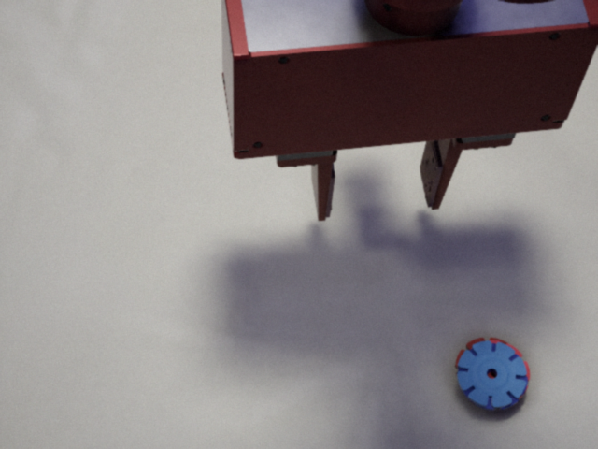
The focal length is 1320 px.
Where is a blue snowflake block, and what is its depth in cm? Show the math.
Location: (470, 363)
Endpoints: (487, 404), (496, 343)
Size in the image = sqrt((496 - 487)^2 + (404 - 343)^2) = 62 px
Actual size: about 3.0 cm
Depth = focal length * actual size / size in the image = 1320 * 3.0 / 62 = 63.9 cm
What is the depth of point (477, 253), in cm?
65.9
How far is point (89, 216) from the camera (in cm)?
66.1
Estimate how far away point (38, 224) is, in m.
0.66
